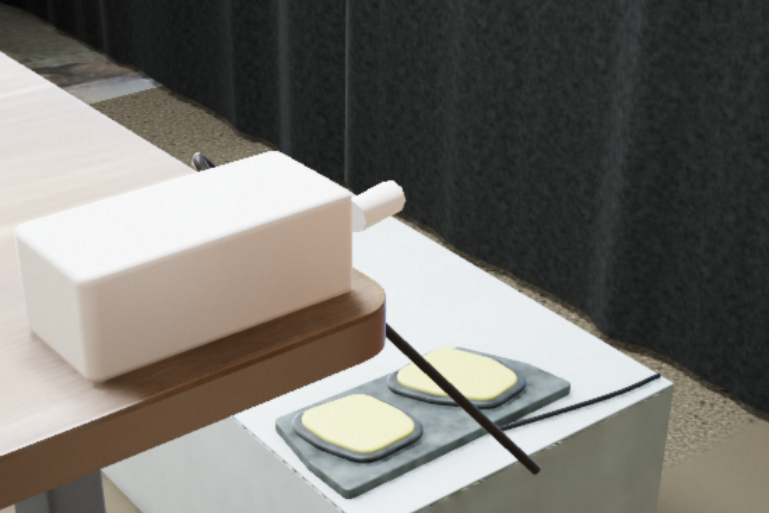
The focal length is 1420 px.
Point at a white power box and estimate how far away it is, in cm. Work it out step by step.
Pixel: (127, 259)
Edges: (25, 313), (352, 218)
Span in the image = √((352 − 25)² + (313 − 218)²) = 341 px
Actual span ≈ 14.7 cm
Distance from the camera = focal length × actual span / span in the image = 1420 × 14.7 / 341 = 61.2 cm
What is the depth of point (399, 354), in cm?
168.0
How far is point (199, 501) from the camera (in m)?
1.73
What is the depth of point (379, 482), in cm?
145.6
